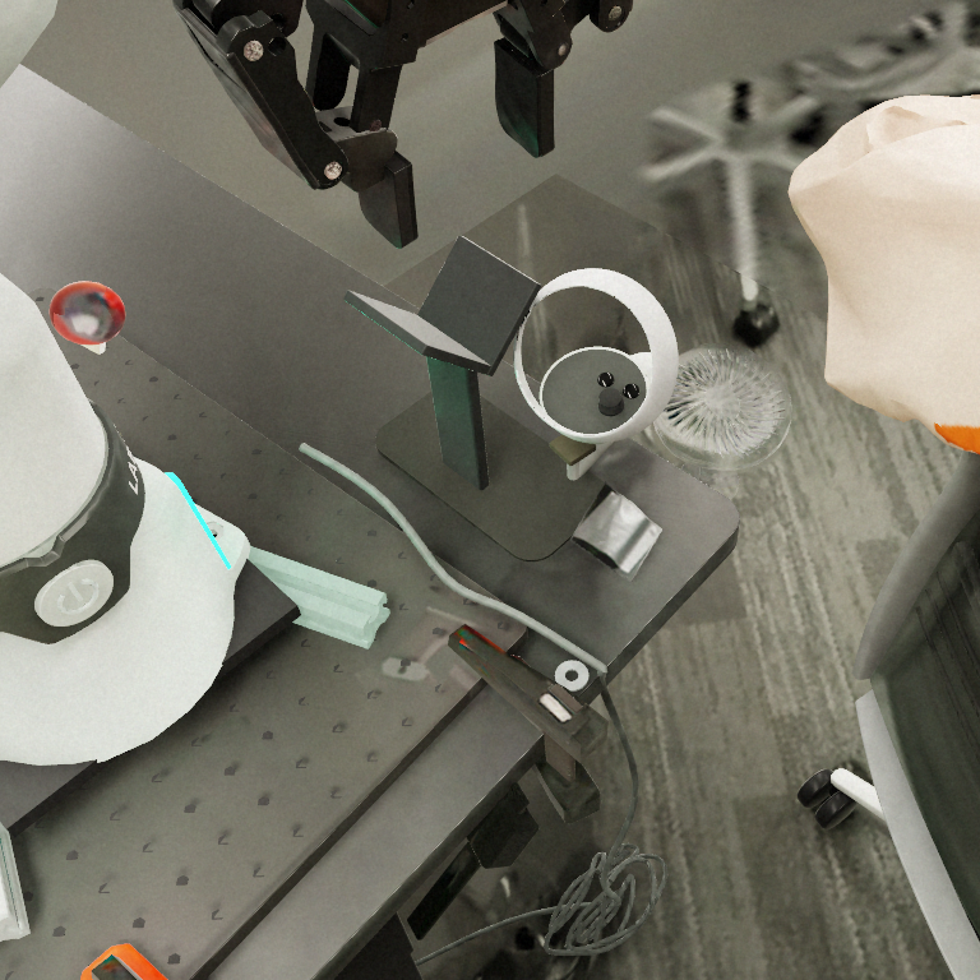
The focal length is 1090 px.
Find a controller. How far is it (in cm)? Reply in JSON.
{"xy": [642, 389], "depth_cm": 65.0}
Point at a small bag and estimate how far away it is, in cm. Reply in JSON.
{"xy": [605, 530], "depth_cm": 67.6}
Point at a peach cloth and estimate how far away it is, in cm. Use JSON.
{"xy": [956, 209], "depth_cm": 35.0}
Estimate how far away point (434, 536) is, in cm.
67.8
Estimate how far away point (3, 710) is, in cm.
50.7
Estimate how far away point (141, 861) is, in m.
0.535
